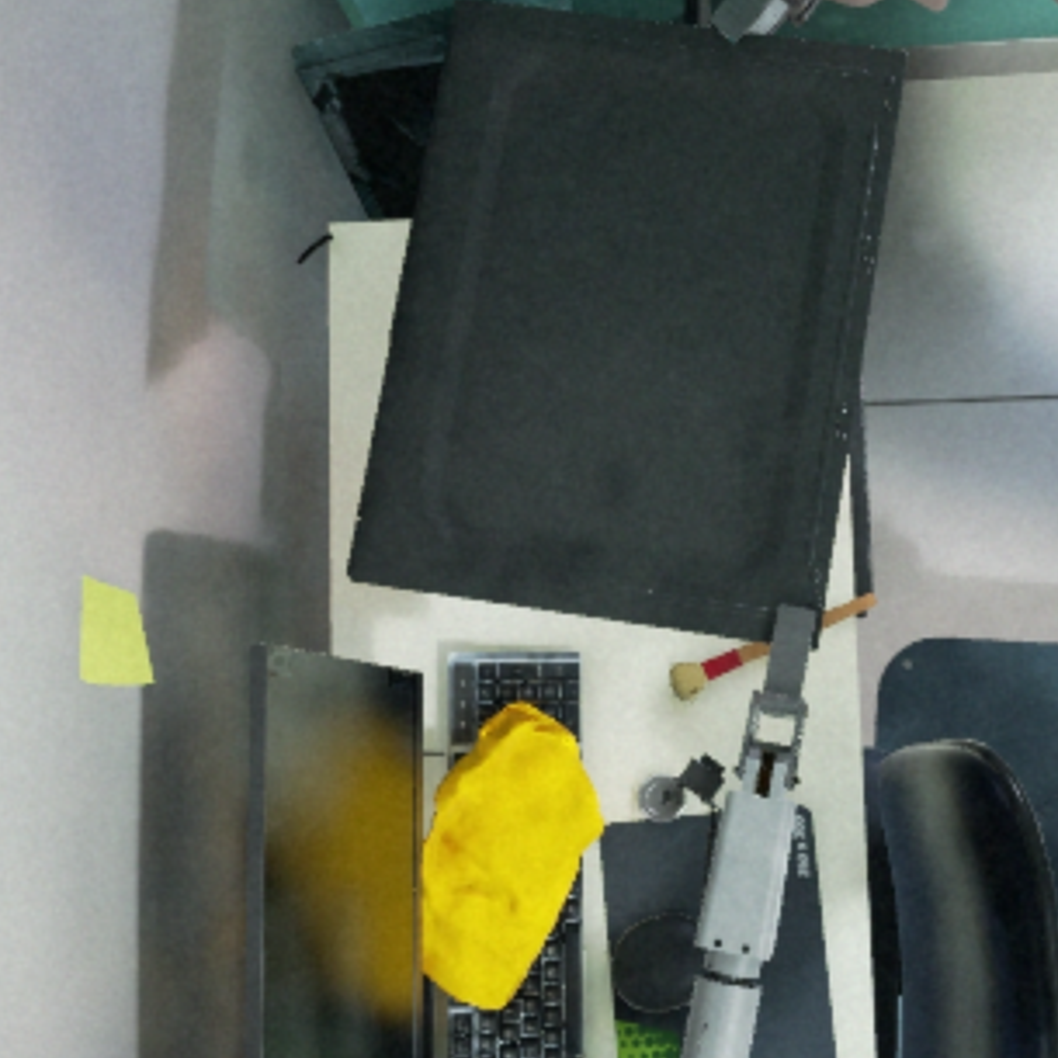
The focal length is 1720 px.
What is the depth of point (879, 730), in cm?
205.9
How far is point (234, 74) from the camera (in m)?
1.638
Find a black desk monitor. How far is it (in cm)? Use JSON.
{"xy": [345, 1031], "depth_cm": 130.3}
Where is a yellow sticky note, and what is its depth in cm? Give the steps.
Pixel: (112, 646)
Edges: (116, 586), (116, 682)
Size in pixels = 682 - 586 = 96 px
Actual size ~ 7.3 cm
Distance = focal length * actual size / size in pixels = 1720 * 7.3 / 96 = 130.8 cm
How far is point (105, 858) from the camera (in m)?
1.266
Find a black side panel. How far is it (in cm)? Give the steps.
Pixel: (688, 327)
Edges: (581, 616), (671, 24)
Size in pixels = sqrt((671 - 581)**2 + (616 - 24)**2) = 599 px
Actual size ~ 39.8 cm
Distance = focal length * actual size / size in pixels = 1720 * 39.8 / 599 = 114.3 cm
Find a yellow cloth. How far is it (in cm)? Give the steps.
Pixel: (508, 803)
Edges: (431, 981), (561, 727)
Size in pixels = sqrt((561 - 431)**2 + (981 - 727)**2) = 285 px
Actual size ~ 24.9 cm
Distance = focal length * actual size / size in pixels = 1720 * 24.9 / 285 = 150.3 cm
